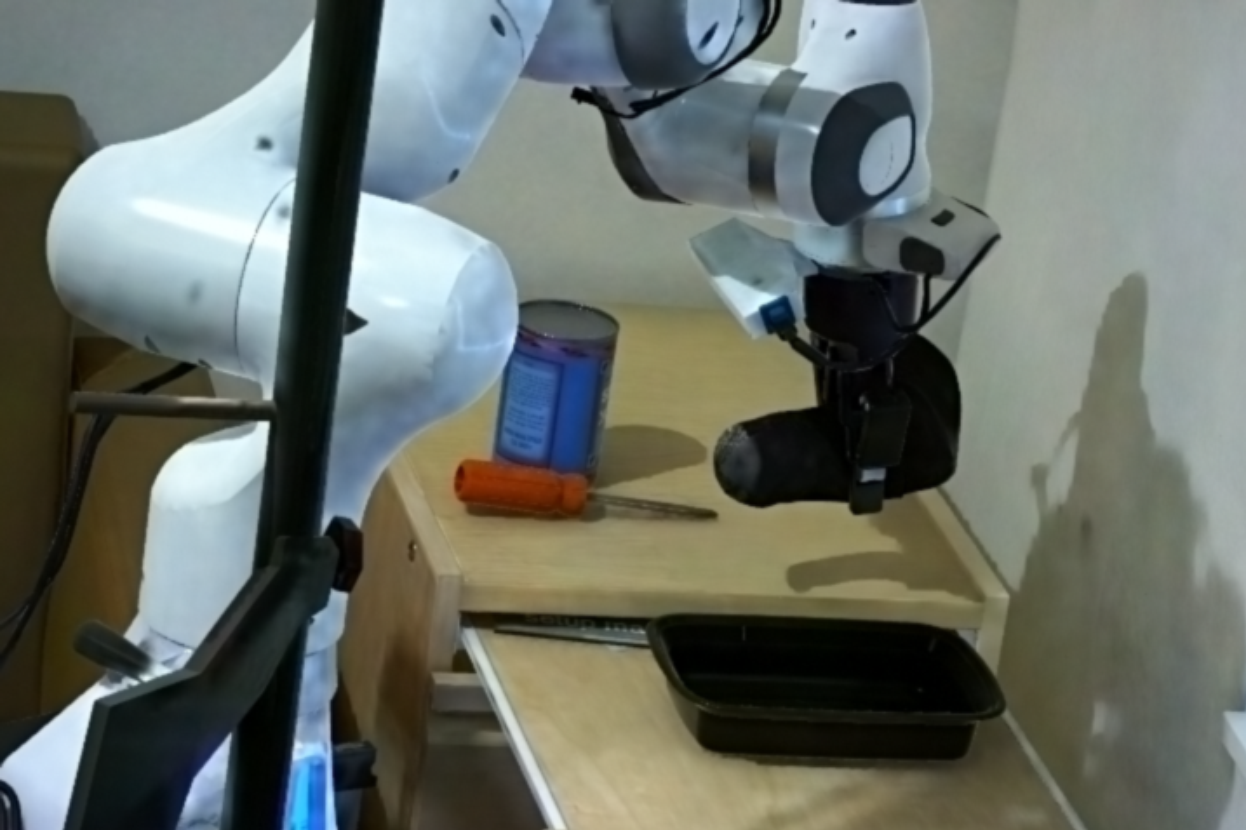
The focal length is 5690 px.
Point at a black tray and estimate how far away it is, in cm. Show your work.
Position in the image: (710, 669)
Edge pixels: (666, 681), (1003, 694)
Apparent span = √((1003 − 666)² + (694 − 681)²) = 337 px
Actual span ≈ 22.5 cm
Depth = focal length × actual span ÷ apparent span = 5690 × 22.5 ÷ 337 = 379.9 cm
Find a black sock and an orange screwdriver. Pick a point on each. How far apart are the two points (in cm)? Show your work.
Black sock: pixel (766, 461), depth ≈ 371.6 cm
Orange screwdriver: pixel (519, 486), depth ≈ 380.6 cm
Difference across the image ≈ 16.8 cm
Depth difference = 380.6 − 371.6 = 9.0 cm
Distance = √(difference across the image² + depth difference²) = √(16.8² + 9.0²) = 19.1 cm
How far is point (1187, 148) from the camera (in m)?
3.787
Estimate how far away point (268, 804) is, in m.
2.701
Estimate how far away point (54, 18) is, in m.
4.071
